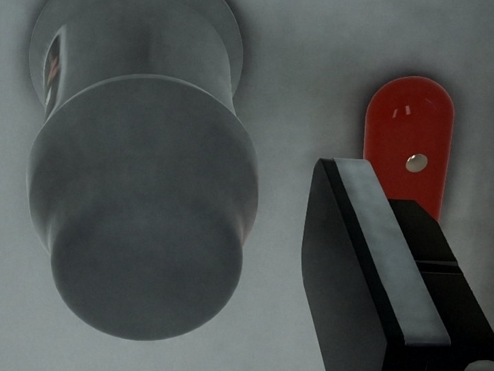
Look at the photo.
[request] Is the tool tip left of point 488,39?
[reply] Yes.
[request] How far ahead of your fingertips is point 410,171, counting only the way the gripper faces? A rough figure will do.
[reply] 5 cm.
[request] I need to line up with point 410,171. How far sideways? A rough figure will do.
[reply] 6 cm to the right.
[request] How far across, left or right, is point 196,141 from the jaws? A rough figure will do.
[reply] 1 cm to the right.
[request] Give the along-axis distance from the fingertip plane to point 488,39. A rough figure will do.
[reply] 6 cm.
